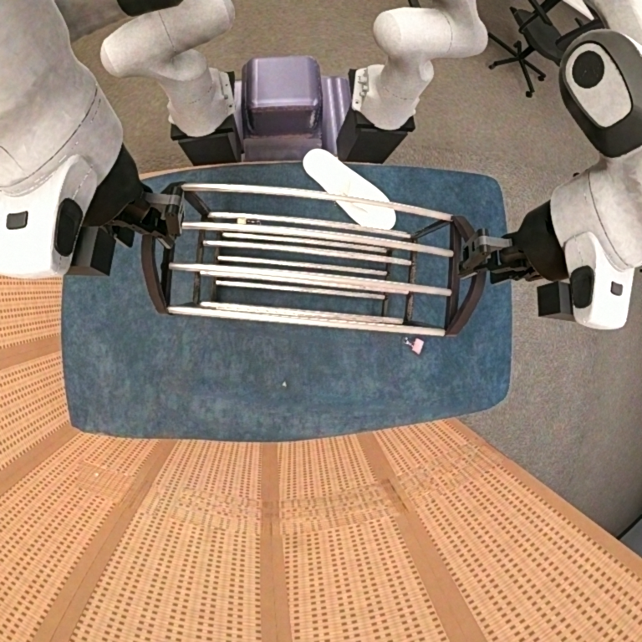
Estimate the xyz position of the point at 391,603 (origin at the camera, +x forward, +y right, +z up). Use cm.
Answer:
(47.9, 15.5, -62.3)

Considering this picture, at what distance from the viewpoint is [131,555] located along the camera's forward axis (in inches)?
20.71

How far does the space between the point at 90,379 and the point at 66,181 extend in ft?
2.713

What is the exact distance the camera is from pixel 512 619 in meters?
0.323

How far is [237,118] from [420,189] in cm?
77.8

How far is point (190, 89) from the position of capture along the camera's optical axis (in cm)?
48.8

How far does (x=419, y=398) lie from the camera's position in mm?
840

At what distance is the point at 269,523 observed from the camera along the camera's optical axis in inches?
32.24

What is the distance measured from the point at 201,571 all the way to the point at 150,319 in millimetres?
659

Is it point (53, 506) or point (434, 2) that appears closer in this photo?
point (434, 2)

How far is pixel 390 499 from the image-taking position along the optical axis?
2.838 feet

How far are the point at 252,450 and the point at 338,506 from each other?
54.0cm

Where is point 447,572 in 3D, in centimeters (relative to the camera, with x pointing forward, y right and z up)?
(52.1, 29.4, -58.3)

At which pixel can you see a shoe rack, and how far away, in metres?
(159, 288), 0.345 metres

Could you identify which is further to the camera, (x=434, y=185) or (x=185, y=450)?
(x=185, y=450)

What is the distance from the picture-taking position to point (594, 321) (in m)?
0.170

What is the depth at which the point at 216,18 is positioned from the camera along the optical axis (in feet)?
1.095

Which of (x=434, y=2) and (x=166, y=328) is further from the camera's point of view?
(x=166, y=328)
